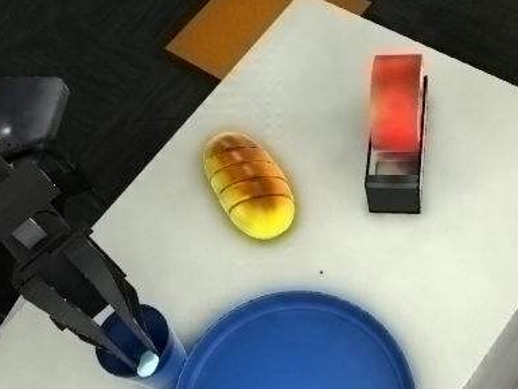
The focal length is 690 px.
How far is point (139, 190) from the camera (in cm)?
83.7
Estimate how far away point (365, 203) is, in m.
0.776
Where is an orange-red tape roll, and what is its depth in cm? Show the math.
Location: (401, 89)
Opposite edges: (392, 213), (401, 53)
Size in the image = sqrt((401 - 392)^2 + (213 - 53)^2) = 160 px
Physical size ≈ 16.6 cm
Depth = focal length * physical size / size in the image = 690 * 16.6 / 160 = 71.6 cm
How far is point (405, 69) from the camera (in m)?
0.693
